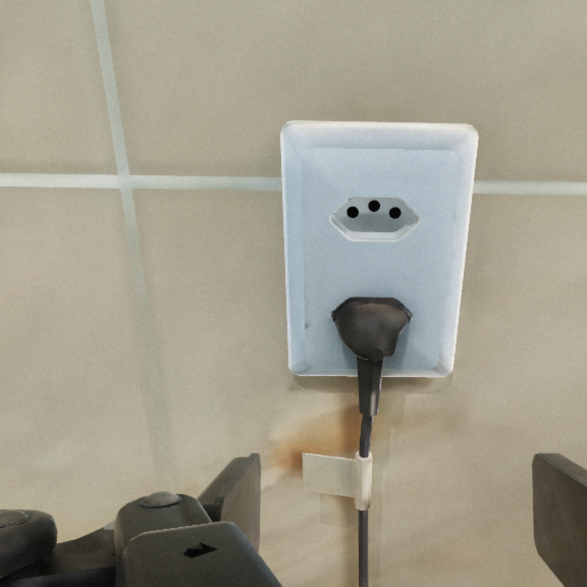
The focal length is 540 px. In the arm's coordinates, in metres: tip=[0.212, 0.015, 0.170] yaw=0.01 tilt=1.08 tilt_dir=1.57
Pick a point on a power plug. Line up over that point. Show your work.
Power plug: at (369, 316)
Spot straight below the gripper: below the image
Error right in the image ≈ -0.002 m
Error up in the image ≈ 0.117 m
Image right, in the arm's axes = (cos(yaw), sin(yaw)) = (cos(0.01), sin(0.01)) = (1.000, 0.010)
Image up, in the arm's axes = (-sin(yaw), cos(yaw)) = (-0.010, 1.000)
Move = error right * image right + error up * image up = -0.002 * (1.000, 0.010) + 0.117 * (-0.010, 1.000) = (-0.003, 0.117) m
New position = tip + move = (0.212, 0.015) + (-0.003, 0.117) = (0.209, 0.132) m
Length of the move = sqrt((-0.003)^2 + 0.117^2) = 0.117 m
Lined up before moving (within 0.02 m)? 0.117 >= 0.02, so no
